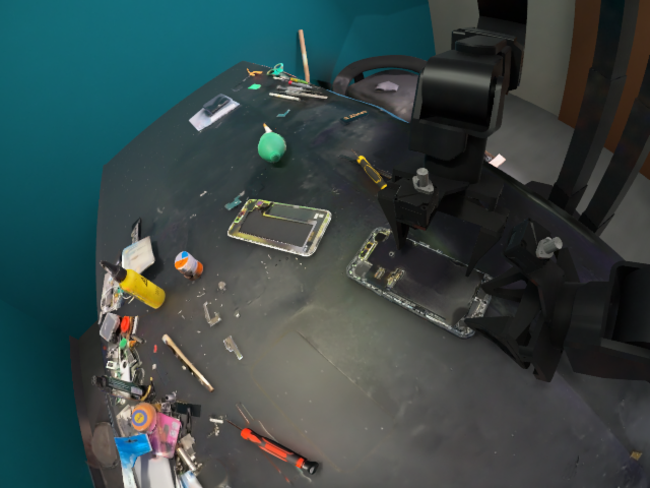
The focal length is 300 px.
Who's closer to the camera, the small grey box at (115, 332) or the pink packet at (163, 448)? pink packet
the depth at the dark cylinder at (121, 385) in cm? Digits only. 30.1
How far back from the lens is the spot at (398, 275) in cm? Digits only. 33.0
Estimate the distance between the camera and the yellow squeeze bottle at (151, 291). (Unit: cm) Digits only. 40.5
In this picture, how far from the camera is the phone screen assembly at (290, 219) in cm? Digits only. 43.3
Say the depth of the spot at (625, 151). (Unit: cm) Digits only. 28.7
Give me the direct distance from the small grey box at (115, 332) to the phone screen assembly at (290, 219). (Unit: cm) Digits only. 36.8
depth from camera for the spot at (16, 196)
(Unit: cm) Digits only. 88.5
